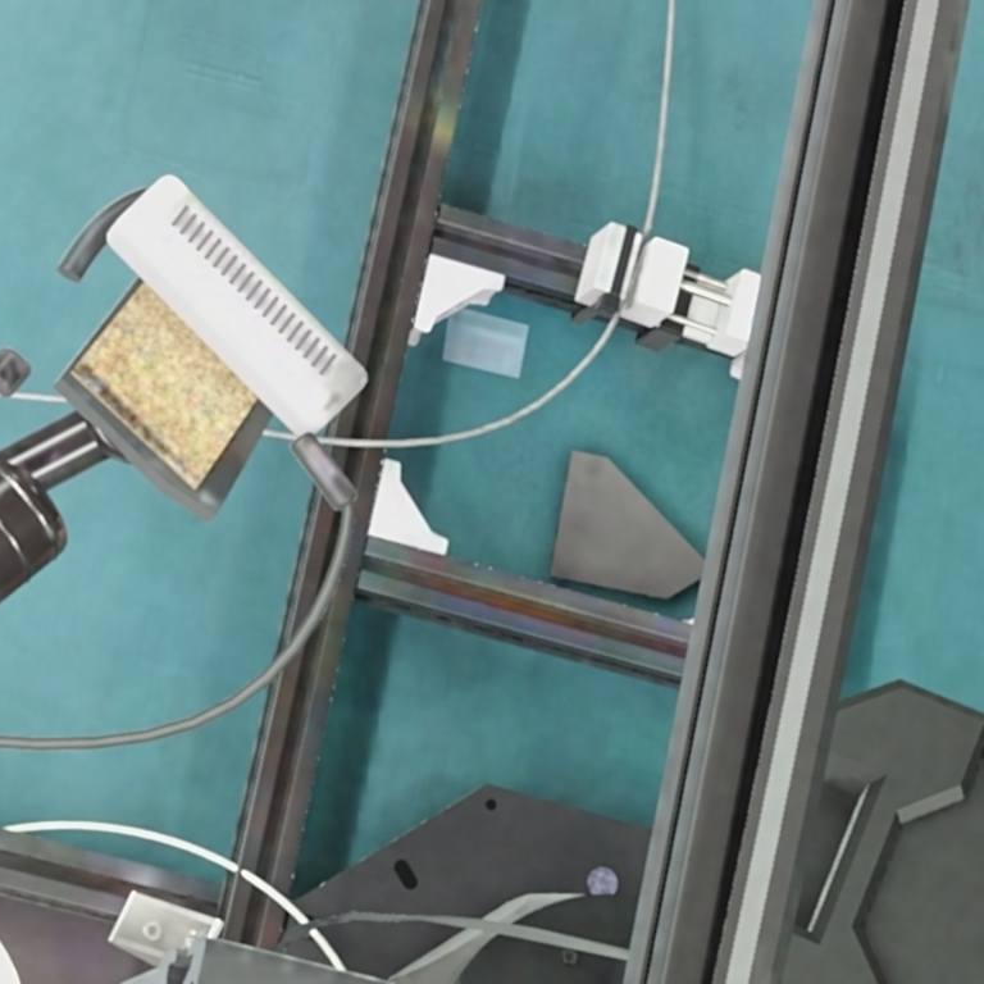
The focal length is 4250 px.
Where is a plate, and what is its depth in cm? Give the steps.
Position in the image: (605, 502)
Endpoints: (560, 513), (682, 537)
Size in pixels = sqrt((682 - 560)^2 + (537 - 513)^2) = 124 px
True size ≈ 4.6 cm
Distance from the camera = focal length * true size / size in pixels = 4250 * 4.6 / 124 = 157.7 cm
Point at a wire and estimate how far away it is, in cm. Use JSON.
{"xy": [664, 117], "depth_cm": 154.2}
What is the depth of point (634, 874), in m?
1.483
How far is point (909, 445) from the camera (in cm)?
158.6
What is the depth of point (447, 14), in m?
1.536
